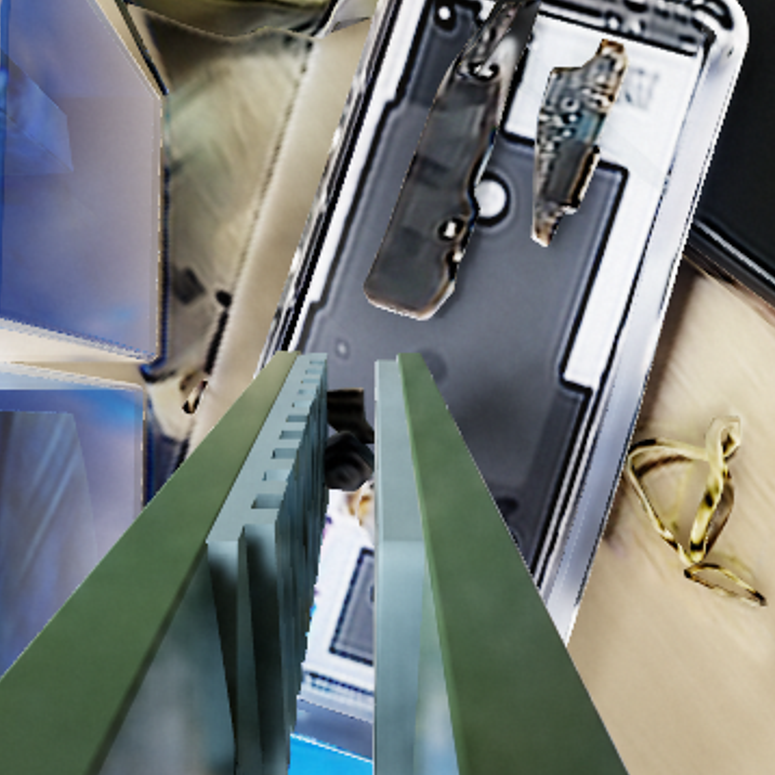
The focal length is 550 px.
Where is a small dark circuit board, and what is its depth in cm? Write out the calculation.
Location: (585, 89)
Opposite edges: (535, 239), (595, 50)
Size in the image = √((595 − 535)² + (239 − 50)²) = 198 px
Actual size ≈ 4.2 cm
Depth = focal length × actual size / size in the image = 550 × 4.2 / 198 = 11.7 cm
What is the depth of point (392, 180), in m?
0.119
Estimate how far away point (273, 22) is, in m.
0.134
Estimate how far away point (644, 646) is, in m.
0.130
